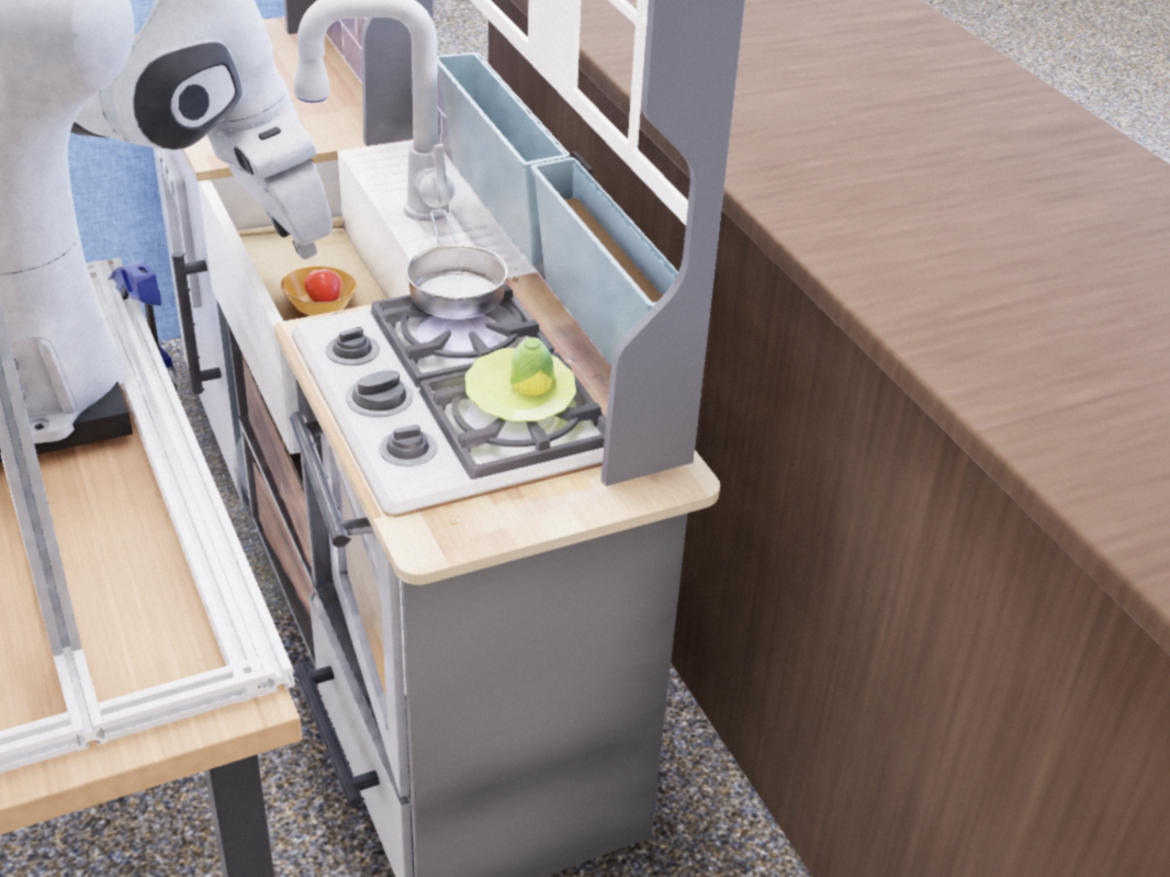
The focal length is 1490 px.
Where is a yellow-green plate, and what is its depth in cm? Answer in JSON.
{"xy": [508, 406], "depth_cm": 130.0}
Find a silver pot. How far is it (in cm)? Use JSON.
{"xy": [481, 271], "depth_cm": 146.8}
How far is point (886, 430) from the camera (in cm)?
127.0
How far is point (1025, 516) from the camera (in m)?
1.12
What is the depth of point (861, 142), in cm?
150.2
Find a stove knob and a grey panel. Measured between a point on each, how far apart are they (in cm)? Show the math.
Stove knob: at (382, 384), depth ~ 131.5 cm
Grey panel: at (394, 825), depth ~ 148.3 cm
Difference across the image ~ 43.4 cm
Depth difference = 148.3 - 131.5 = 16.8 cm
Straight-line distance = sqrt(difference across the image**2 + depth difference**2) = sqrt(43.4**2 + 16.8**2) = 46.5 cm
